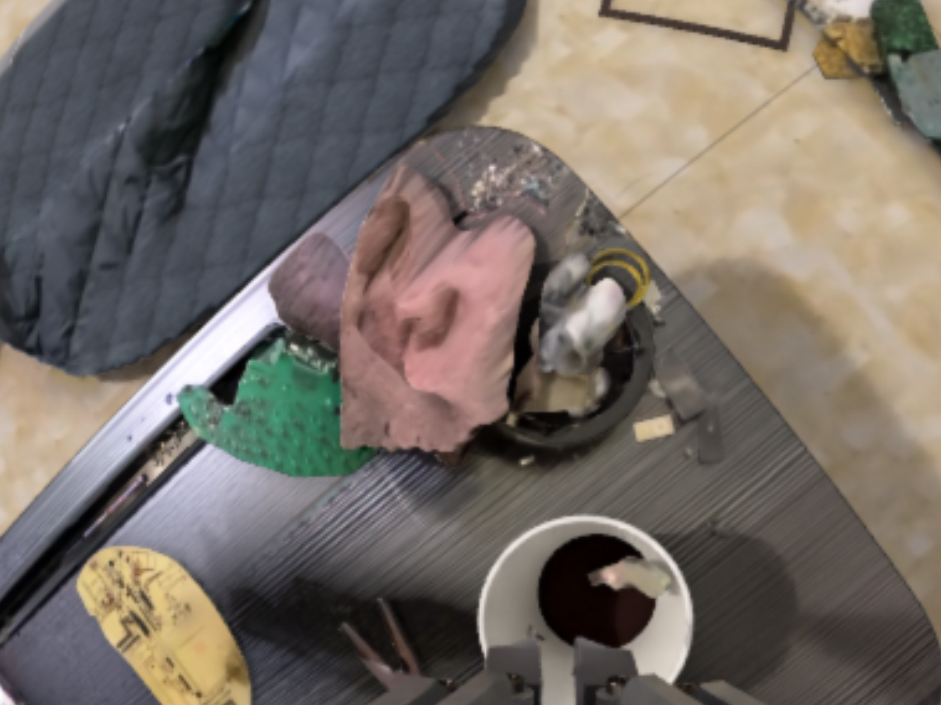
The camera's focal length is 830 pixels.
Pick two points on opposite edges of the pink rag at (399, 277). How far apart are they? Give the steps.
True size ≈ 13.4 cm
Edges: (371, 446), (417, 171)
Size in pixels = sqrt((417 - 371)^2 + (446 - 171)^2) = 279 px
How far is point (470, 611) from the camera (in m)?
0.388
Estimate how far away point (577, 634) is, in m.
0.369
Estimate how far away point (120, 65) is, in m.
0.660
